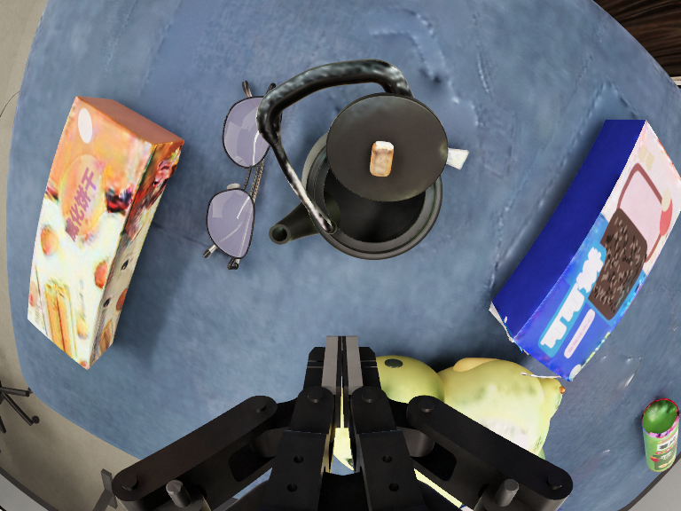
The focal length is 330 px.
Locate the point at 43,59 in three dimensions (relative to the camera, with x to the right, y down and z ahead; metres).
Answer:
(-0.290, -0.191, 0.194)

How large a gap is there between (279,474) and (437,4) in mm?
286

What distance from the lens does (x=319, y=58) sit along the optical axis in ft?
0.689

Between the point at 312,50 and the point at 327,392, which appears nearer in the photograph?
the point at 327,392

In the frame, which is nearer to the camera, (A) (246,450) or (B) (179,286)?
(A) (246,450)

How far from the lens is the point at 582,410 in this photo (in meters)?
0.321

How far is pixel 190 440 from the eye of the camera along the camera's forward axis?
8.0 centimetres

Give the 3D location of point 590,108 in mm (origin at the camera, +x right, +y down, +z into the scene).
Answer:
(217, -127, 214)

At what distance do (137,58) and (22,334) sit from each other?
0.378 m

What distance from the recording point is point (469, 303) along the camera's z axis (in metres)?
0.269

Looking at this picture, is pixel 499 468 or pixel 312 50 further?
pixel 312 50

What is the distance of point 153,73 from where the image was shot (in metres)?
0.209

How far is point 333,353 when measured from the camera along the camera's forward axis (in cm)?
12.9

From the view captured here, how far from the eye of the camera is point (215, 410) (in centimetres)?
30.9

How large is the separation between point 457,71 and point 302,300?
0.708 feet

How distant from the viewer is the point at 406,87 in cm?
14.6

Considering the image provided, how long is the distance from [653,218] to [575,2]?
0.658 feet

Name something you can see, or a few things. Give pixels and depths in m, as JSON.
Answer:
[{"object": "dark teapot", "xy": [384, 235], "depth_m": 0.247}, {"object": "black framed eyeglasses", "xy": [247, 145], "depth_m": 0.213}, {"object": "green can", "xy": [658, 435], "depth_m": 0.283}, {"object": "orange biscuit box", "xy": [75, 309], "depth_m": 0.217}]
